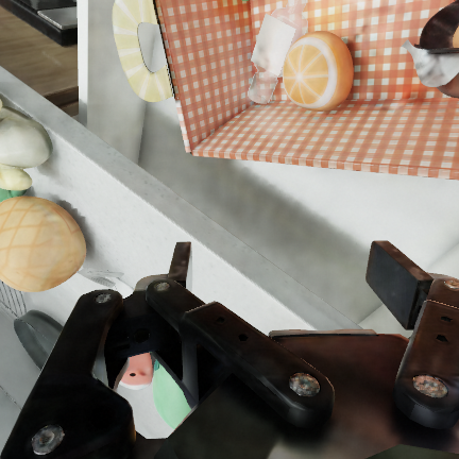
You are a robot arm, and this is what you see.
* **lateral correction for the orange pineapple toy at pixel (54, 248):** left
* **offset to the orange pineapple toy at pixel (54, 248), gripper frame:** 17.4 cm left, 6.0 cm down, 13.1 cm forward
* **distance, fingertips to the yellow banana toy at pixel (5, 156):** 24.2 cm
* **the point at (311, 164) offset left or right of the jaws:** 3.9 cm right
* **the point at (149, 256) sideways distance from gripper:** 8.7 cm left
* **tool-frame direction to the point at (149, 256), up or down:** down
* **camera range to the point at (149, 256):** 31.1 cm
